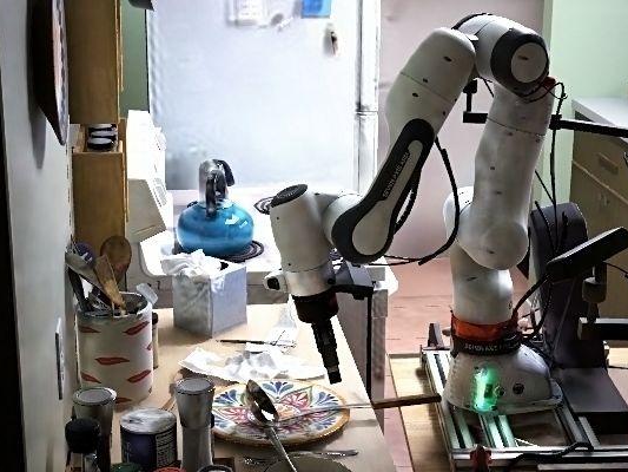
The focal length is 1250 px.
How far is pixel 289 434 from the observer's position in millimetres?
2153

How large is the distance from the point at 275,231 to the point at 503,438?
555mm

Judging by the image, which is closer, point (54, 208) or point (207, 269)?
point (54, 208)

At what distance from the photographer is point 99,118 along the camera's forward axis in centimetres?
235.4

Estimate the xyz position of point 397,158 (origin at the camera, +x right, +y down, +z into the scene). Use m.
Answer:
(0.137, -0.126, 2.037)

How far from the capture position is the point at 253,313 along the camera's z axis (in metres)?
2.753

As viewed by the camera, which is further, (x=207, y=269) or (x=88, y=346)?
(x=207, y=269)

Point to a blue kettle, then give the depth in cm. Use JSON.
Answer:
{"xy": [237, 229], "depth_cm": 309.2}

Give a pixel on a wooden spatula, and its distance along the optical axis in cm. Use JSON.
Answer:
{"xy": [113, 290], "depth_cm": 221.8}

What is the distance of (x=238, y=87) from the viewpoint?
3.705 metres

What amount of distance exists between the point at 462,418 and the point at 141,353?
597 millimetres

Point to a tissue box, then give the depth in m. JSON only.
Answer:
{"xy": [199, 301], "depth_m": 2.601}

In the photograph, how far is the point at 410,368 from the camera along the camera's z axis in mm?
2593

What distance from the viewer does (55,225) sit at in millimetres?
2016

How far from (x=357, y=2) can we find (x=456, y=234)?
159.7cm

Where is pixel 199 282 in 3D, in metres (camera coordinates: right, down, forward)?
(-0.235, 0.096, 2.569)

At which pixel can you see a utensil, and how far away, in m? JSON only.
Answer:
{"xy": [253, 392], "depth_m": 2.225}

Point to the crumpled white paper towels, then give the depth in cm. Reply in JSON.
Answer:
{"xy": [263, 364], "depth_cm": 245.0}

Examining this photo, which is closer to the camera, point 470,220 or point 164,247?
point 470,220

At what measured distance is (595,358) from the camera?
2.465 metres

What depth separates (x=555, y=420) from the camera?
2.351 meters

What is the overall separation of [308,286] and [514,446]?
0.459 meters
